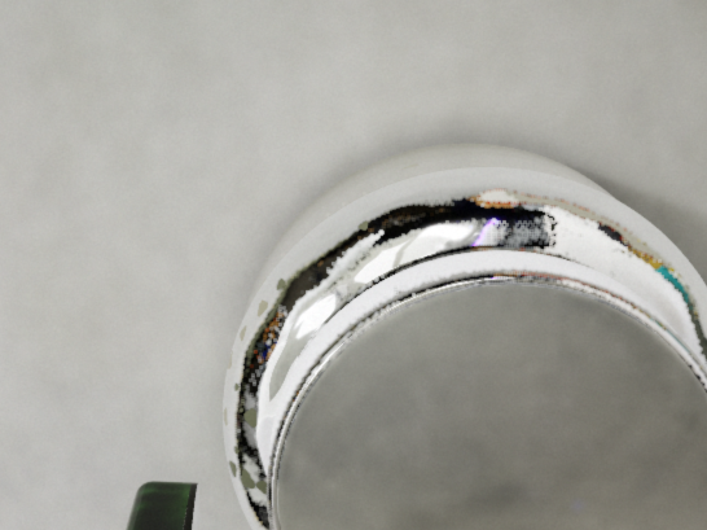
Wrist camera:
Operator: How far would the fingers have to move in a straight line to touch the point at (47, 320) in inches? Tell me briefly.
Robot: The point at (47, 320) sits 4.2 inches from the gripper's fingertips.
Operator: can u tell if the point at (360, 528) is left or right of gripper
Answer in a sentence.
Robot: Relative to the end effector, the point at (360, 528) falls on the left.
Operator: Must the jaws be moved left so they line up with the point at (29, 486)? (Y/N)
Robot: Y
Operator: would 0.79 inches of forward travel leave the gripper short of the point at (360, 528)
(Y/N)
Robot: N
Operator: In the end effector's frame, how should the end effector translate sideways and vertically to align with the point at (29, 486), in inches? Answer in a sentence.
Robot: It's 3.3 inches left and 1.2 inches down in the gripper's frame.
